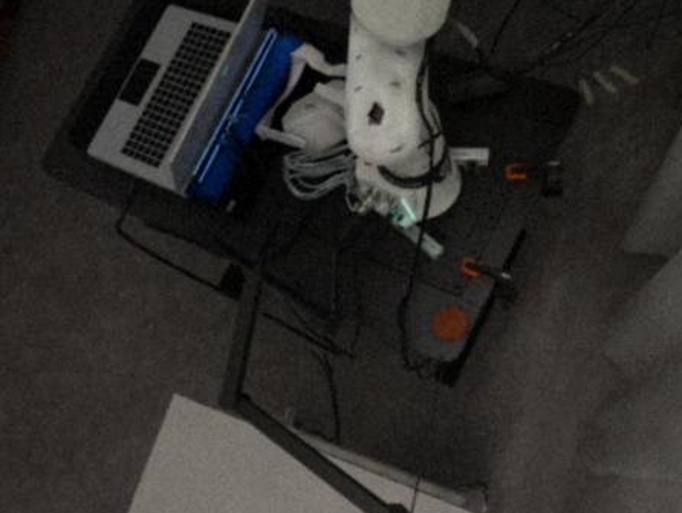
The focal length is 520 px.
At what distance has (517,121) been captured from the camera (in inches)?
43.17

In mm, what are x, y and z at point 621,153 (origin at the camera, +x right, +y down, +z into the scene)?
(994, -353, 1870)

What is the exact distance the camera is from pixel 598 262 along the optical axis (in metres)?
1.766

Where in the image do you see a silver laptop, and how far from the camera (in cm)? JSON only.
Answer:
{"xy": [184, 120], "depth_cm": 119.3}

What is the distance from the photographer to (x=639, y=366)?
4.741ft

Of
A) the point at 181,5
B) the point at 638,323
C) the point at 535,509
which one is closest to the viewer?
the point at 638,323

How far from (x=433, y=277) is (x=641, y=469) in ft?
1.618

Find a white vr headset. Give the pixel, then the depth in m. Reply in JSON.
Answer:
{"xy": [321, 121], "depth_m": 1.120}

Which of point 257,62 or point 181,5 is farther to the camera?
point 181,5

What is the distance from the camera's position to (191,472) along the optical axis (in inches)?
46.20

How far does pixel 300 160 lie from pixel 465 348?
895 mm

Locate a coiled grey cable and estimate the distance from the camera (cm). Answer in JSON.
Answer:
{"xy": [331, 184], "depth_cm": 114.0}

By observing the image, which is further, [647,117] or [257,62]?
[647,117]

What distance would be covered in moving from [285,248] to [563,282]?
3.576 ft

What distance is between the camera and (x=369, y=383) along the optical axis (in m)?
1.860

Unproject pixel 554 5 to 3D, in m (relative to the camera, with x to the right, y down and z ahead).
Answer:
(0.830, -0.954, 2.137)

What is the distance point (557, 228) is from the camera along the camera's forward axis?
6.060 ft

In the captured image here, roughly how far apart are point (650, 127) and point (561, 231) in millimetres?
481

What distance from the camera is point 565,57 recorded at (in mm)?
2059

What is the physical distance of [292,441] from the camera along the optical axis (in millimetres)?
686
